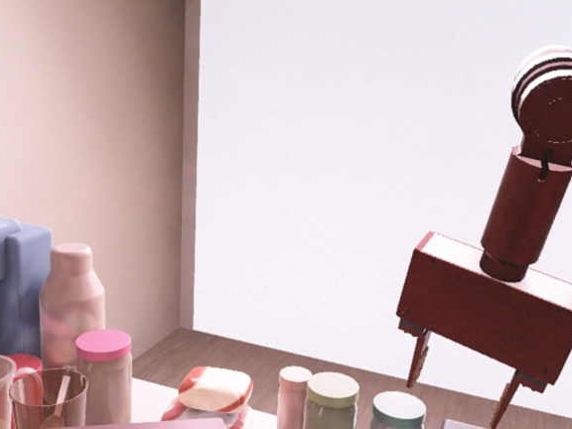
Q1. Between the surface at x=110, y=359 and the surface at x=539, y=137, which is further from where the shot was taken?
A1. surface at x=110, y=359

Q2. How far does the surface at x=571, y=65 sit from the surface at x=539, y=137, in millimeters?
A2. 57

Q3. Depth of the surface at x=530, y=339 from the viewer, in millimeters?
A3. 518

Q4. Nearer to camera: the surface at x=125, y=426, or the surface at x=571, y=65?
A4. surface at x=125, y=426

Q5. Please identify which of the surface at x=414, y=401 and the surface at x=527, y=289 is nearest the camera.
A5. surface at x=527, y=289

